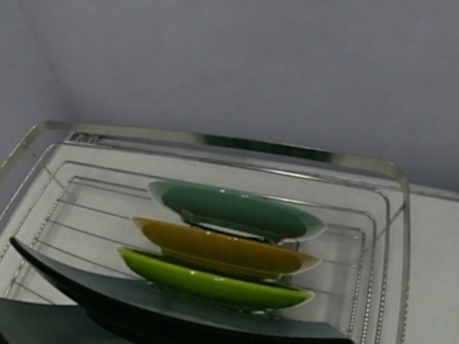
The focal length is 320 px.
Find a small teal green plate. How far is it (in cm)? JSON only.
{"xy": [260, 213], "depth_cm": 20.2}
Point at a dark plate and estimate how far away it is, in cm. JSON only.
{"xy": [104, 303], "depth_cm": 10.0}
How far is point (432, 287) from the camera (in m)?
0.275
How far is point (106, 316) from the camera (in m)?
0.109
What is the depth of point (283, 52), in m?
0.317
